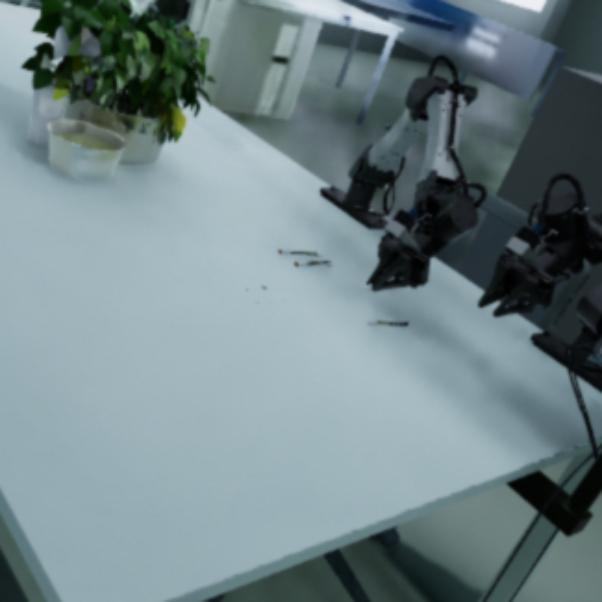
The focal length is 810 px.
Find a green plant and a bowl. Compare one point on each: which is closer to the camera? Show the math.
Green plant: pixel (121, 110), depth ≈ 178.6 cm
Bowl: pixel (82, 169), depth ≈ 160.6 cm
Depths: 160.6 < 178.6
Closer: bowl
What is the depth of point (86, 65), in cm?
159.3
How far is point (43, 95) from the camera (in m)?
1.669
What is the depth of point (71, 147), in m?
1.579
